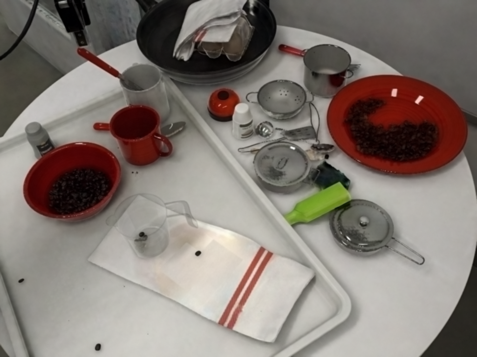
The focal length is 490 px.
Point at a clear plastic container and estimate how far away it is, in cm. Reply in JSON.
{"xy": [152, 245], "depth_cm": 75.9}
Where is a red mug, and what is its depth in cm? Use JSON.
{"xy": [131, 121], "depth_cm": 93.5}
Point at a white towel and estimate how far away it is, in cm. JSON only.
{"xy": [197, 23], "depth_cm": 107.8}
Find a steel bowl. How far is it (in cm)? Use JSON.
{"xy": [276, 108], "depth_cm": 99.7}
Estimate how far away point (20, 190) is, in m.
0.91
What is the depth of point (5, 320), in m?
0.73
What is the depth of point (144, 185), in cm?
89.8
